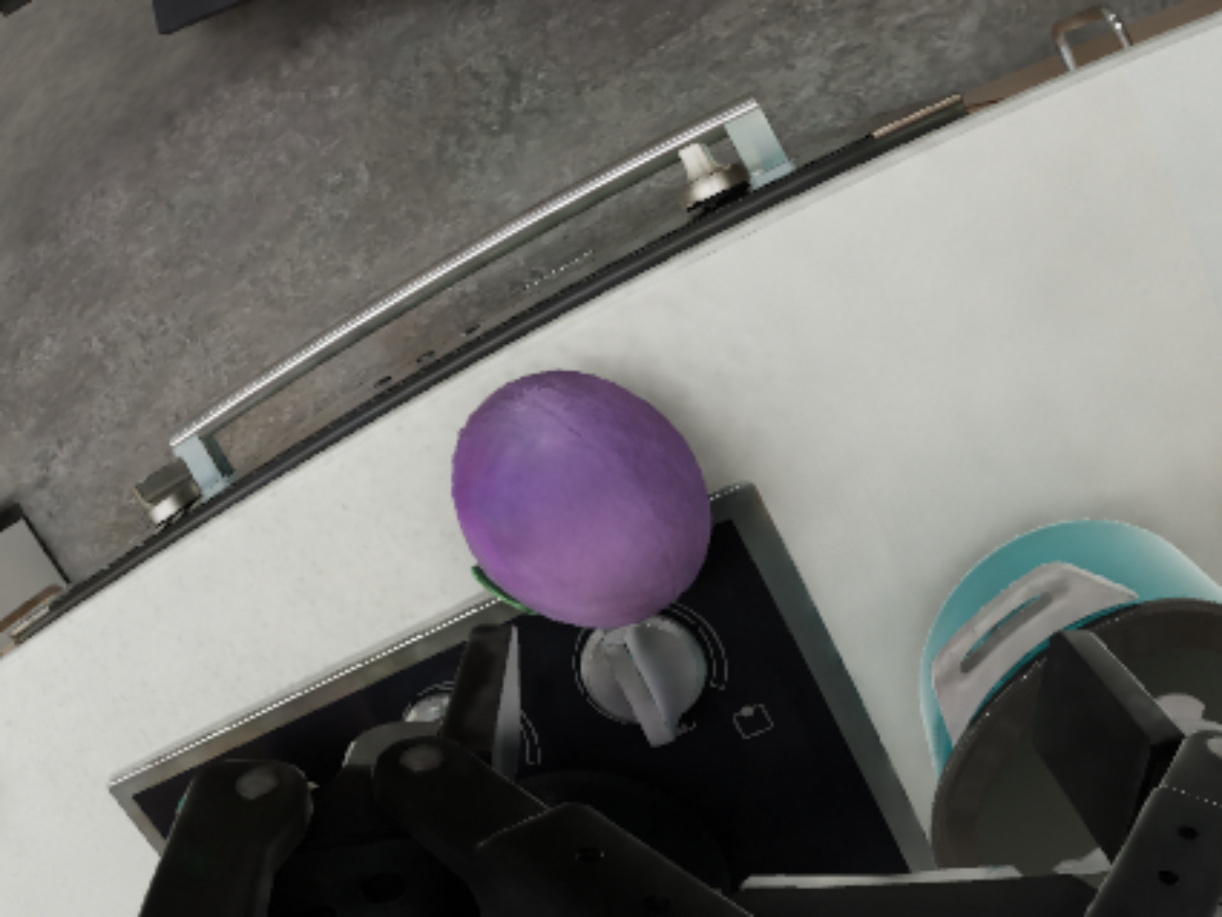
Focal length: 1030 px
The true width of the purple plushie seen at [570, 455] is 2.8 in.
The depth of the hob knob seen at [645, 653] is 13.2 in.
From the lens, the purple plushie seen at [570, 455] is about 10.5 in away.
